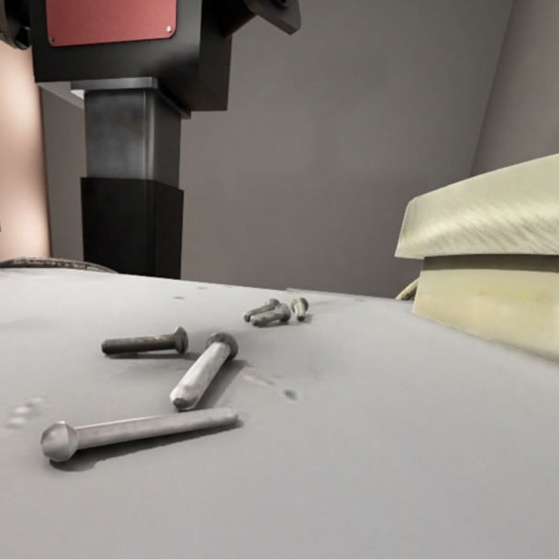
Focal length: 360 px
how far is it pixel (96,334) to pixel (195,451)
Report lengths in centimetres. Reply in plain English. distance from pixel (96,334) to pixel (195,451) is roughly 6 cm
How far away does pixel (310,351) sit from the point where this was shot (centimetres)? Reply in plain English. Pixel (310,351) is at a depth of 9 cm.
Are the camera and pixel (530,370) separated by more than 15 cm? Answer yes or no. no
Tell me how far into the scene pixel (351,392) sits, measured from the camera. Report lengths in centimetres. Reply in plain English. The range from the camera to pixel (351,392) is 7 cm.
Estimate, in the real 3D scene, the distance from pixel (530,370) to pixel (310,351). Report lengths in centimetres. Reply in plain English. The distance separating pixel (530,370) and pixel (310,351) is roughly 5 cm.
